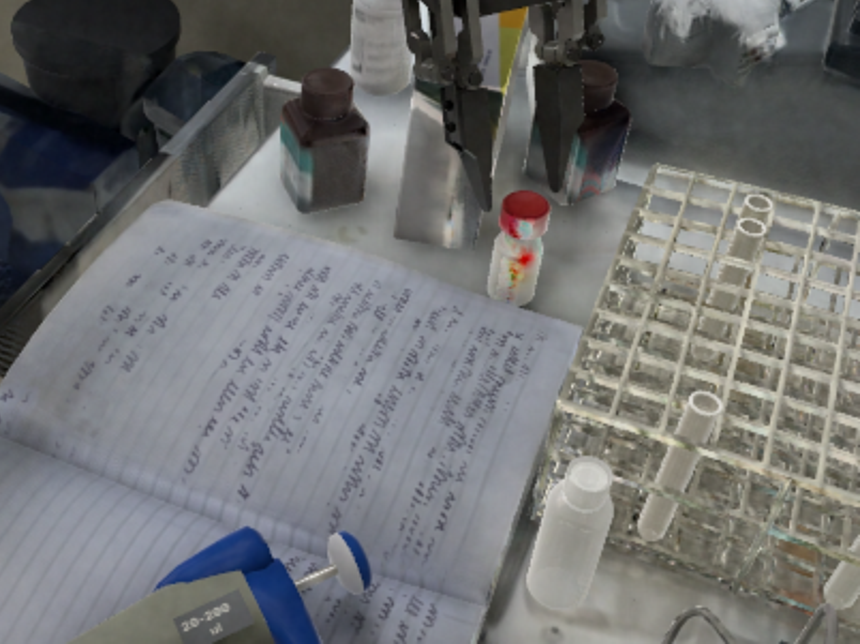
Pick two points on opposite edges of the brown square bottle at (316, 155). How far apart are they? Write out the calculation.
Actual span ~ 4.8 cm
Opposite edges: (280, 154), (367, 157)
Span in pixels = sqrt((367 - 280)**2 + (157 - 154)**2) = 87 px
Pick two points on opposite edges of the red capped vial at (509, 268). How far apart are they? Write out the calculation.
Actual span ~ 2.3 cm
Opposite edges: (490, 265), (538, 273)
Span in pixels = sqrt((538 - 490)**2 + (273 - 265)**2) = 49 px
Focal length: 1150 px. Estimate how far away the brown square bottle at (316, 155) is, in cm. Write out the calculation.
Depth = focal length * actual span / span in pixels = 1150 * 4.8 / 87 = 63.4 cm
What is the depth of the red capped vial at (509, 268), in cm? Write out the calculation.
Depth = focal length * actual span / span in pixels = 1150 * 2.3 / 49 = 54.0 cm
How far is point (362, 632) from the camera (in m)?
0.413
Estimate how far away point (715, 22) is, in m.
0.572
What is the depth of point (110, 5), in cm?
180.8
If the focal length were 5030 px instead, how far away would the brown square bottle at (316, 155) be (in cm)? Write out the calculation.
Depth = focal length * actual span / span in pixels = 5030 * 4.8 / 87 = 277.5 cm
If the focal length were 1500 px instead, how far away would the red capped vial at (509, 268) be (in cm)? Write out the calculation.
Depth = focal length * actual span / span in pixels = 1500 * 2.3 / 49 = 70.4 cm
